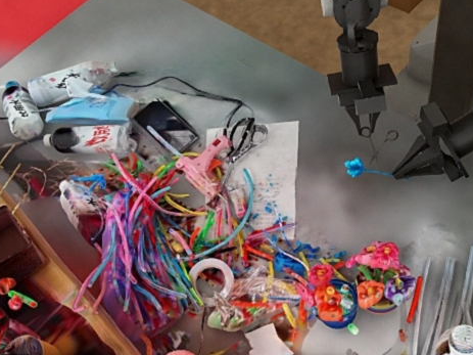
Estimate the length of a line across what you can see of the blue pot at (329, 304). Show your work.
Actual size ≈ 6.9 cm
Opposite edges: (313, 313), (345, 281)
Apparent size = √((345 - 313)² + (313 - 281)²) = 45 px
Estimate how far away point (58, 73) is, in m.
1.147
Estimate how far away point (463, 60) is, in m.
1.265
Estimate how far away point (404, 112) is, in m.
1.618
